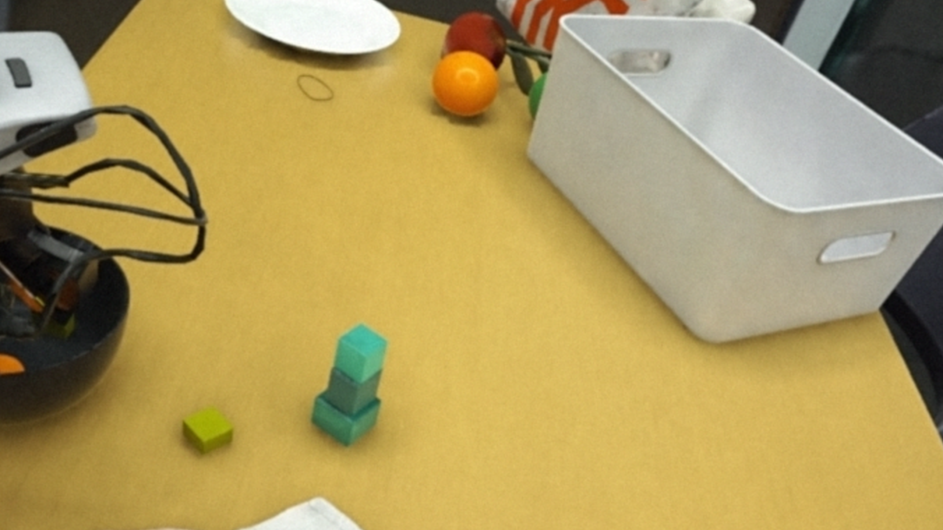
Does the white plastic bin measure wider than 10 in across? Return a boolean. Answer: true
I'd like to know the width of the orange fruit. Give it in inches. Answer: About 3.2 in across.
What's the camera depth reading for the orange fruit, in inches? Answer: That's 42.7 in.
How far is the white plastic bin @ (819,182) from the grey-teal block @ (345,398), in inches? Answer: They're about 27.1 in apart.
